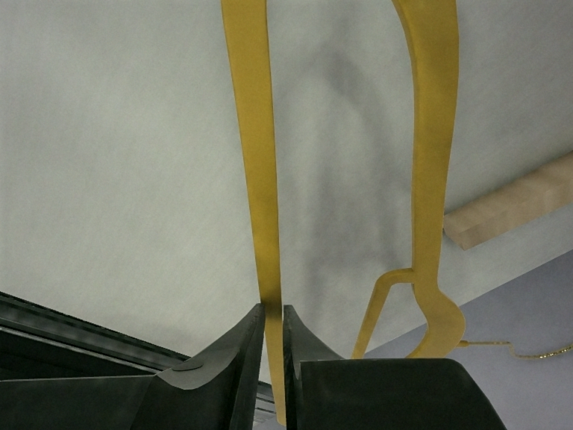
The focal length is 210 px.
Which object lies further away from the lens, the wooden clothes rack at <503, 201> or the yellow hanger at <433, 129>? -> the wooden clothes rack
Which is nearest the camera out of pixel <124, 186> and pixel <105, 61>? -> pixel <105, 61>
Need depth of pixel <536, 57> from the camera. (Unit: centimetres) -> ~10.9 cm
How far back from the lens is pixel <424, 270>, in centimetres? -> ~11.0 cm
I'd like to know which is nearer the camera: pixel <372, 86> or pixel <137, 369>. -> pixel <372, 86>
